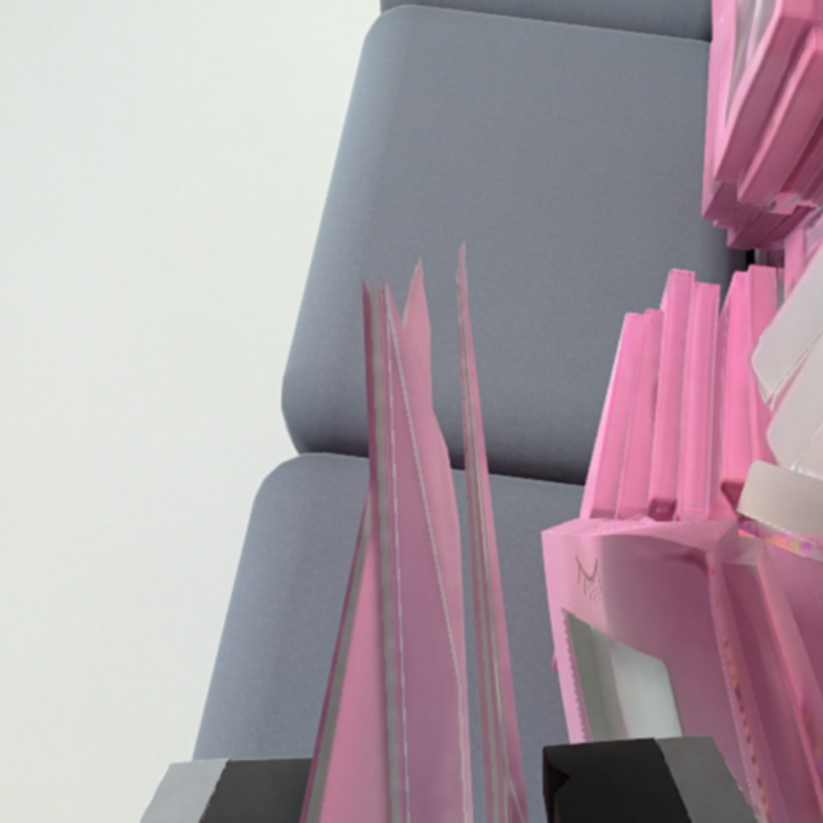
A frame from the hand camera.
With the gripper as reference, the surface at (606,576) sits to the right.
My fingers reach the surface at (810,286) once I move 6 inches to the right, 1 inch up and 14 inches forward.
Depth-wise, along the approach, the surface at (606,576) lies in front of the fingers by 11 inches.
